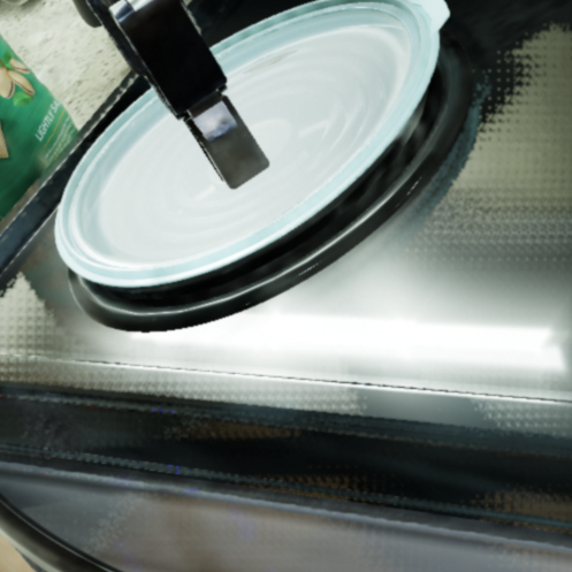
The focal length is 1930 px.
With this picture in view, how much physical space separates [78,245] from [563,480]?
349 mm

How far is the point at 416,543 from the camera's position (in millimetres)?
806

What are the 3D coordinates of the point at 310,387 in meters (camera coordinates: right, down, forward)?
(0.010, 0.042, 0.796)

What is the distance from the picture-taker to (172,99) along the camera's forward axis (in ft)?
2.71

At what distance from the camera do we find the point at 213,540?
92.0cm

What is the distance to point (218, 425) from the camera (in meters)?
0.83

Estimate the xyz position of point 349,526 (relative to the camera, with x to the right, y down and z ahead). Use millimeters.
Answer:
(27, 104, 828)

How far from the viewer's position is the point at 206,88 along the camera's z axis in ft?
2.72

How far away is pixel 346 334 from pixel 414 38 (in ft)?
0.62

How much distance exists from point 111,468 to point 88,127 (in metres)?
0.25

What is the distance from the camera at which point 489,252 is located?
823 mm

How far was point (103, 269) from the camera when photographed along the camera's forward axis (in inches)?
36.71

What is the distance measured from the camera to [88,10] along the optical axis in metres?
1.29

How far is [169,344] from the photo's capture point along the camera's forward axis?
2.957ft

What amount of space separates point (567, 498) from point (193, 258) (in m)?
0.25

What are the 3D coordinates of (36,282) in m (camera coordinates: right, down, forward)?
(-0.132, -0.002, 1.018)

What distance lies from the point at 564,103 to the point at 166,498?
0.862ft
